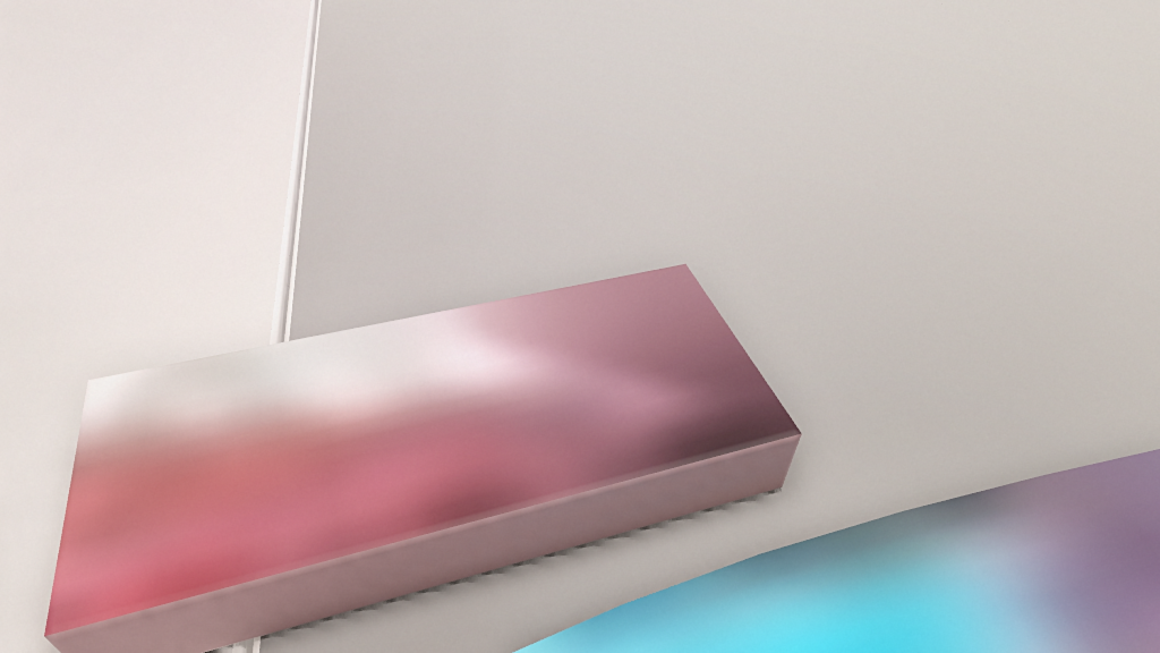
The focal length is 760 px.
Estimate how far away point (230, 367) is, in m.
0.116
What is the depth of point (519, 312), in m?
0.127
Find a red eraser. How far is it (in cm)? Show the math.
Location: (295, 485)
Edges: (62, 532), (774, 393)
Apparent size = sqrt((774 - 62)^2 + (532 - 393)^2) = 725 px
Actual size: about 9.8 cm
Depth = focal length * actual size / apparent size = 760 * 9.8 / 725 = 10.3 cm
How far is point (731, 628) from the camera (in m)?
0.098
